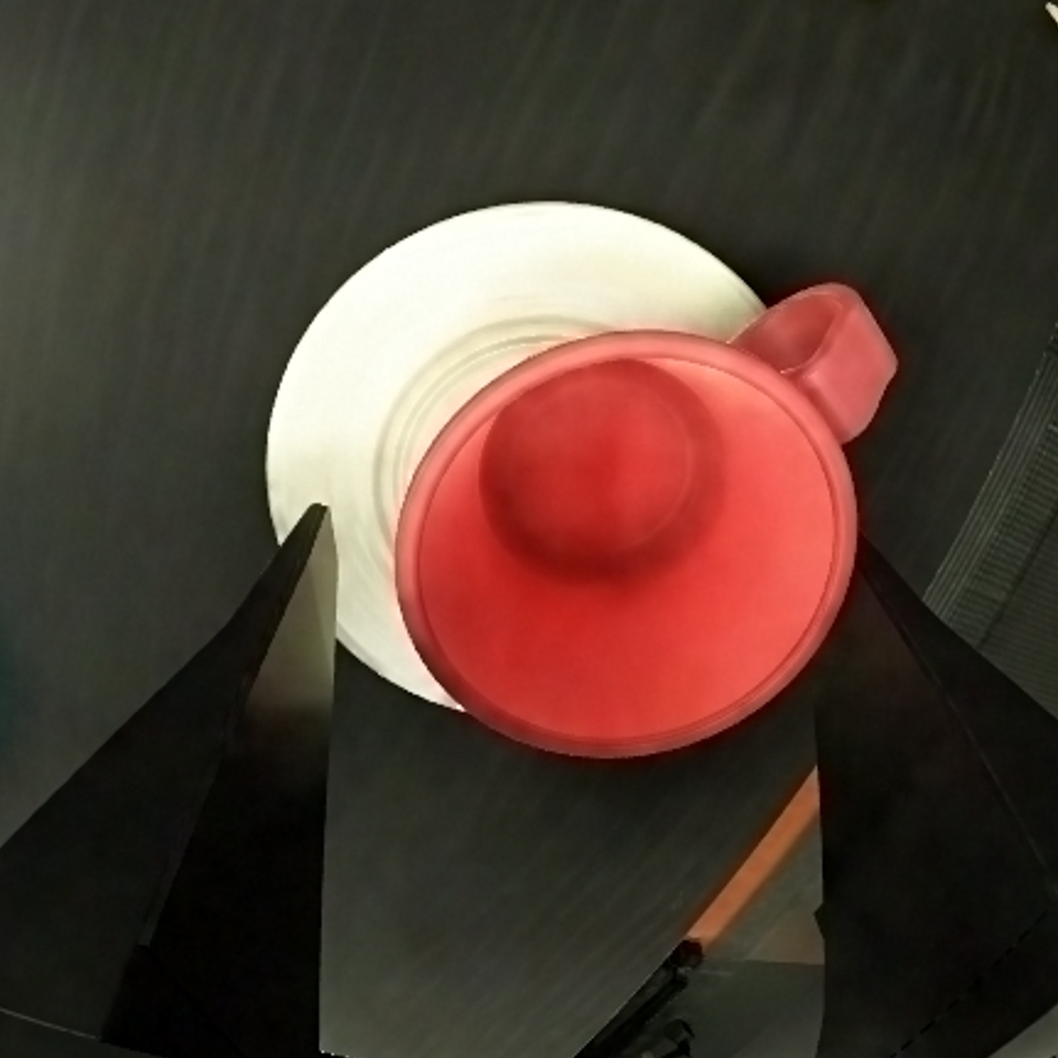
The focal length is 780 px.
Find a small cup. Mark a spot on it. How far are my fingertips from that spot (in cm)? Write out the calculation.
Where the fingertips would meet: pixel (577, 537), depth: about 11.5 cm
Small cup: pixel (710, 492), depth: about 12.9 cm
Ahead = object depth - fingertip depth = 12.9 - 11.5 = 1.4 cm
Right of the fingertips: about 2.4 cm
Down from the fingertips: about -0.6 cm
Straight-line distance = sqrt(ahead^2 + right^2 + down^2) = sqrt(1.4^2 + 2.4^2 + (-0.6)^2) = 2.8 cm
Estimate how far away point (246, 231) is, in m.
0.123
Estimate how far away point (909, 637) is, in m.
0.084
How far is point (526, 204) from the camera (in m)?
0.117
